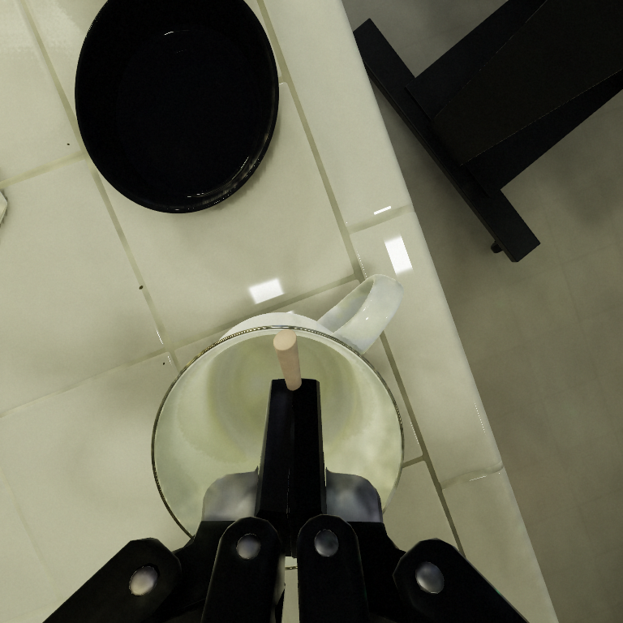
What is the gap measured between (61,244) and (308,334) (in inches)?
6.49

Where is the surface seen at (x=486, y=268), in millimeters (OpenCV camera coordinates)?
(426, -106, 1208)

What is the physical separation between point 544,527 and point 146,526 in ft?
4.27

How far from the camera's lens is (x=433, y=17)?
1142mm

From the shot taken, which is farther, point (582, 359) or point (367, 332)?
point (582, 359)

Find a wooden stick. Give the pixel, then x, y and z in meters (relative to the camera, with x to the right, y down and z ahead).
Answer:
(290, 353), at (-0.004, 0.007, 0.086)

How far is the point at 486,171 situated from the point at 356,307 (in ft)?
3.17

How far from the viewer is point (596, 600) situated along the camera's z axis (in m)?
1.31

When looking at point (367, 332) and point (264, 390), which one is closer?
point (367, 332)

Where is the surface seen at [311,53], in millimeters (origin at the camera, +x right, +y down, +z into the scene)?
(0, -135, 259)

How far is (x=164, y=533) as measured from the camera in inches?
11.07

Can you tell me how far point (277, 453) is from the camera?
11.0 cm

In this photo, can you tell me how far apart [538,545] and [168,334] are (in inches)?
53.39

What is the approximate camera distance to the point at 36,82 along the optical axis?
254mm

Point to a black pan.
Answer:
(137, 85)

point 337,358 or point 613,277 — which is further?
point 613,277

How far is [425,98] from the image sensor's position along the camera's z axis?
1052 mm

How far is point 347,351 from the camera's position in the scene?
0.17m

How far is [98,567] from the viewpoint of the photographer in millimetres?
281
